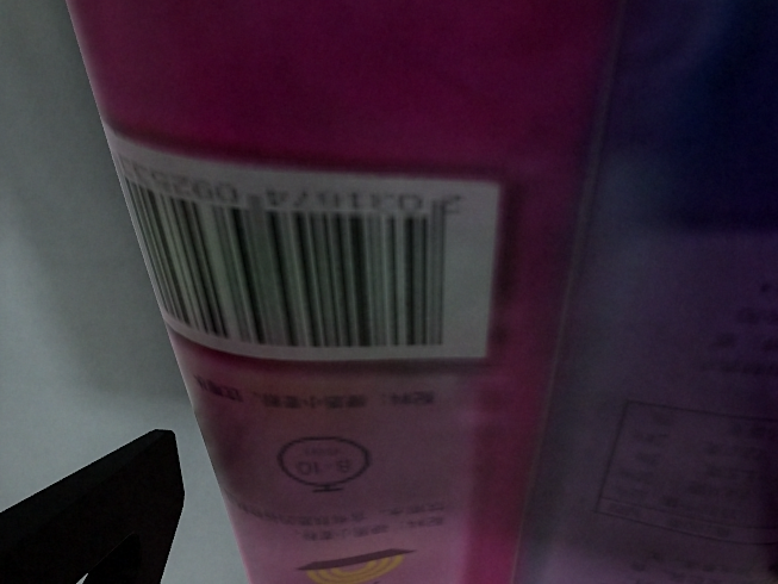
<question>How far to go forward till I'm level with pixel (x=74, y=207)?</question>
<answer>0.7 centimeters</answer>
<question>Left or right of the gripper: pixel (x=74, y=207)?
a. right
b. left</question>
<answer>b.</answer>
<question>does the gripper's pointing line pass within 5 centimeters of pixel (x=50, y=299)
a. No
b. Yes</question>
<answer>a.</answer>
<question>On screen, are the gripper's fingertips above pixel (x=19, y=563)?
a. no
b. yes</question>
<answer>b.</answer>
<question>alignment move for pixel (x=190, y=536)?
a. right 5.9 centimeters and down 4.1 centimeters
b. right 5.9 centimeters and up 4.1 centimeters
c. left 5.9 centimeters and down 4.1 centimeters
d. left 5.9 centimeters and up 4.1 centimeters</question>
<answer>c.</answer>
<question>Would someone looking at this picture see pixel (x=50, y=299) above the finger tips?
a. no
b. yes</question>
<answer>b.</answer>
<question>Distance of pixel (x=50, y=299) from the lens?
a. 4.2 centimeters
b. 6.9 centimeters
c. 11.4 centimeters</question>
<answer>c.</answer>
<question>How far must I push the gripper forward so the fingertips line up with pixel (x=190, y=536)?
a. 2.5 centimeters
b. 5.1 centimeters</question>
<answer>a.</answer>
